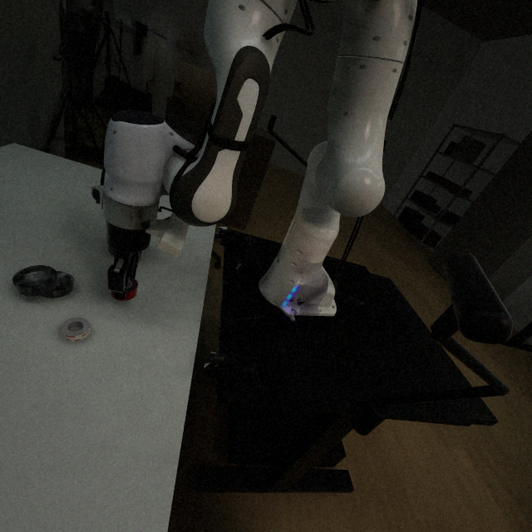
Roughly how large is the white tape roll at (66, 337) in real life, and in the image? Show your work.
Actual span ≈ 4.8 cm
Opposite edges: (75, 317), (75, 341)
Span in pixels = 341 - 317 = 24 px
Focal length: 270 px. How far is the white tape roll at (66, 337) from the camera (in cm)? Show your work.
Depth = focal length × actual span / span in pixels = 270 × 4.8 / 24 = 54.0 cm
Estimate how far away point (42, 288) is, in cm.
52.6
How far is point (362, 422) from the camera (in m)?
0.564
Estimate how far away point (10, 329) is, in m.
0.482
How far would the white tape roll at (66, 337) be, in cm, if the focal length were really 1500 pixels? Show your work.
Depth = focal length × actual span / span in pixels = 1500 × 4.8 / 24 = 300.0 cm
